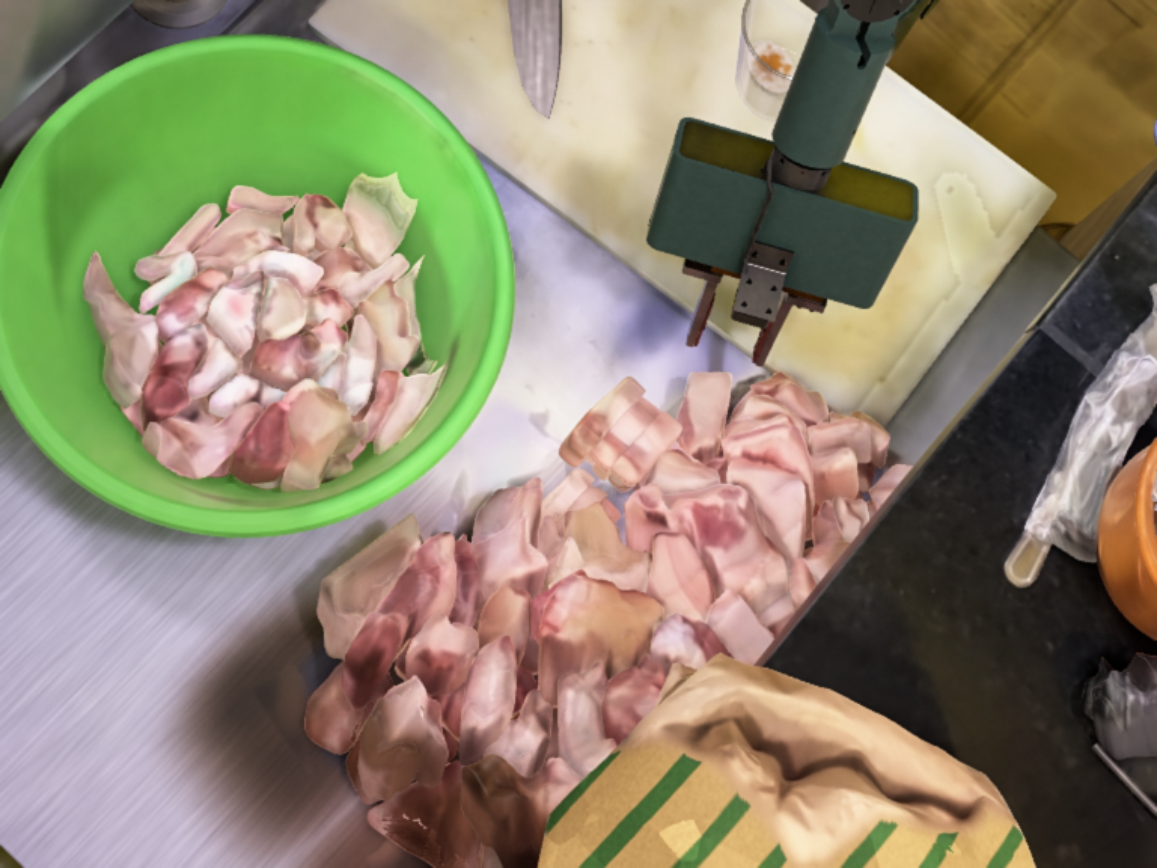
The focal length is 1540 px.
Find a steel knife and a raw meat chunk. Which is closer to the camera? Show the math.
Steel knife: pixel (540, 86), depth: about 115.2 cm
Raw meat chunk: pixel (317, 430), depth: about 99.9 cm
Comparison: 99.9 < 115.2
Closer to the camera: raw meat chunk
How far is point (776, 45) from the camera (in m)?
1.18
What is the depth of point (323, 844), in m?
1.01
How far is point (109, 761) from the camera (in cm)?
101.0
